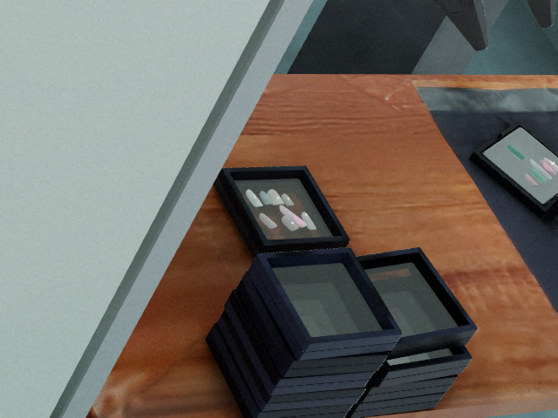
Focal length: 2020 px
### How far away from the viewer does the black display box near [502, 158] sit in metres? Leave out the unit.
1.91

### How far away from the viewer does the spot at pixel [320, 188] sit in metres? Leave out the unit.
1.78

### How far away from the viewer does the black rectangular box near [372, 407] sit in metres? Leave out the unit.
1.58

### How far away from the viewer does the spot at pixel [444, 160] sit in metres? Leave out the unit.
1.89

### How far away from the viewer does the spot at pixel [125, 390] sit in metres? Leave out the unit.
1.50

### How far away from the viewer does the spot at pixel [544, 405] sit in metres? Leave out the unit.
1.71

